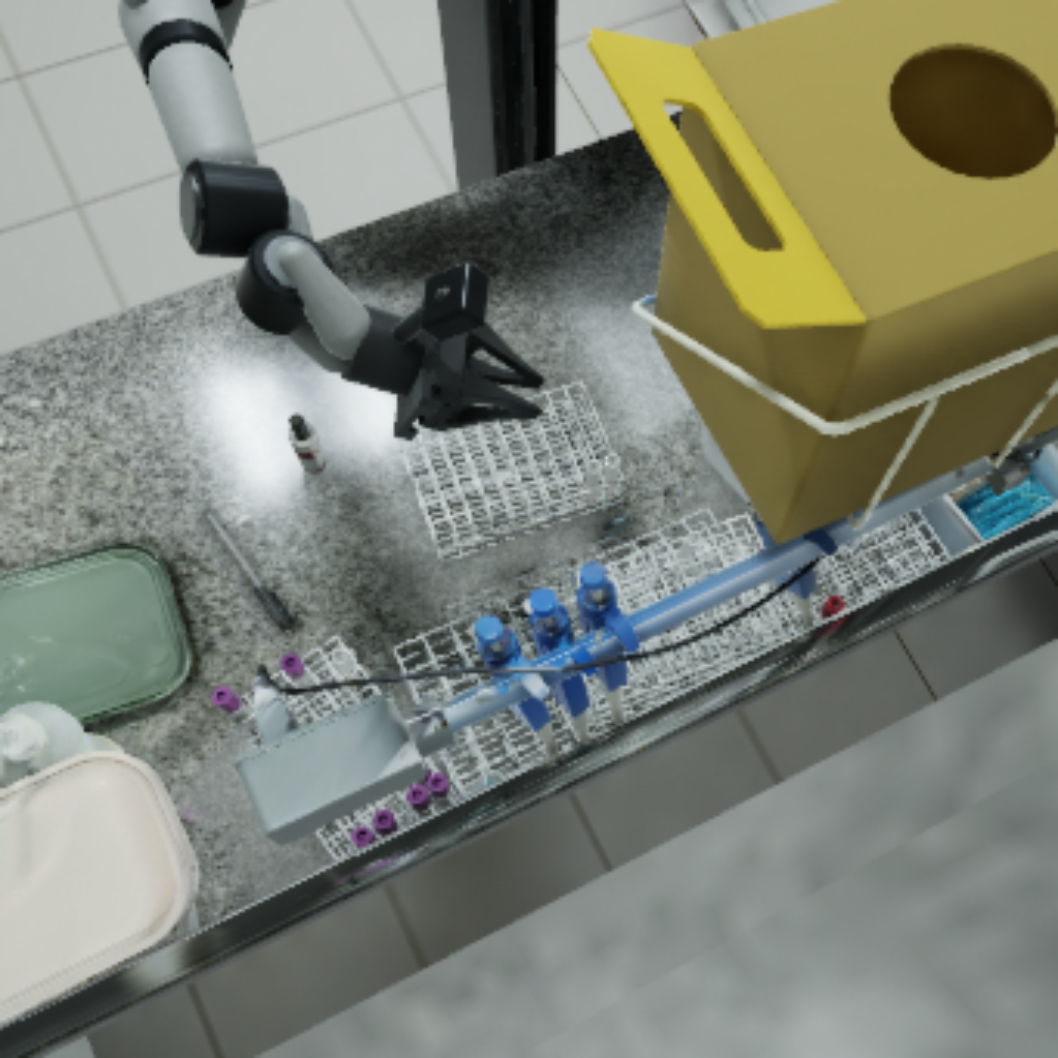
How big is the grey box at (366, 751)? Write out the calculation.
True size: about 12.0 cm
Opposite edges: (251, 804), (446, 716)
Size in the image = sqrt((446 - 251)^2 + (804 - 716)^2) = 214 px
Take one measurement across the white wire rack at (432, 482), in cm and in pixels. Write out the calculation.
True size: about 17.8 cm
Opposite edges: (419, 501), (607, 438)
Size in the image = sqrt((607 - 419)^2 + (501 - 438)^2) = 198 px
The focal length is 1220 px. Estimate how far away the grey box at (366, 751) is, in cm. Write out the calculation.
Distance from the camera = focal length * true size / size in the image = 1220 * 12.0 / 214 = 68.4 cm
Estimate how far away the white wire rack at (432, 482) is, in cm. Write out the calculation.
Distance from the camera = focal length * true size / size in the image = 1220 * 17.8 / 198 = 109.7 cm
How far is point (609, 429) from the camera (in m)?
1.15
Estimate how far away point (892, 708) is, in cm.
200.1
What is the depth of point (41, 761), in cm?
87.1
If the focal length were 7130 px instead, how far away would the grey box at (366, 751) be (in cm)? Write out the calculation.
Distance from the camera = focal length * true size / size in the image = 7130 * 12.0 / 214 = 399.8 cm
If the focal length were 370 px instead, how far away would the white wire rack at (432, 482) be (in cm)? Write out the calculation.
Distance from the camera = focal length * true size / size in the image = 370 * 17.8 / 198 = 33.3 cm
